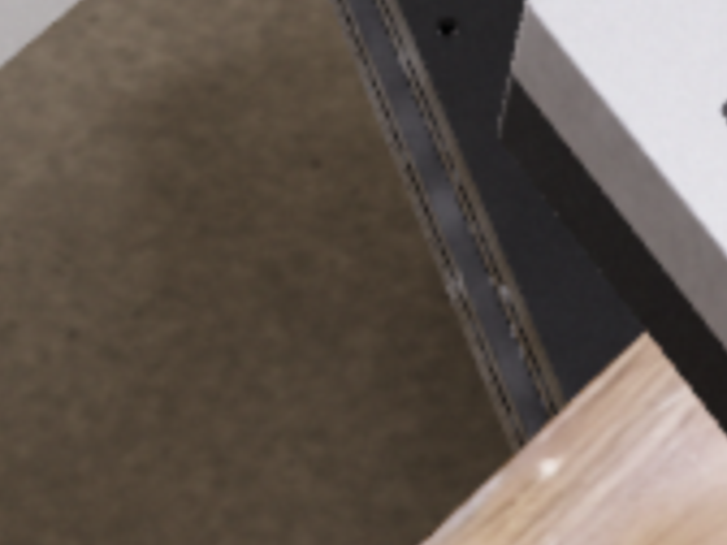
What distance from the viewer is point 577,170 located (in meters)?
0.83

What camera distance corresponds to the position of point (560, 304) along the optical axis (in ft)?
5.62

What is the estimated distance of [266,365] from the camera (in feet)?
7.21

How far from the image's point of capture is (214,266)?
2.24 metres

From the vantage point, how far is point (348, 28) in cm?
198.1

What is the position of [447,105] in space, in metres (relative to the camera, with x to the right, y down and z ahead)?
(0.034, -0.067, 1.786)

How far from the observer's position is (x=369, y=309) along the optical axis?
221.6cm

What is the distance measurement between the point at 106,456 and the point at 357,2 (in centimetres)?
31.8

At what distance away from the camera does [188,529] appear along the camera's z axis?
2.13 meters

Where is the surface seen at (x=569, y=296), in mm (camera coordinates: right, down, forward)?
(79, 9, 1716)

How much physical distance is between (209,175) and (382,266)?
111mm

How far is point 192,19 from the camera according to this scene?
2.36 meters

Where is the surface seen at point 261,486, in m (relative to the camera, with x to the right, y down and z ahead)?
(-0.049, 0.103, 2.148)

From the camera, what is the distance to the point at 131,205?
7.458 feet
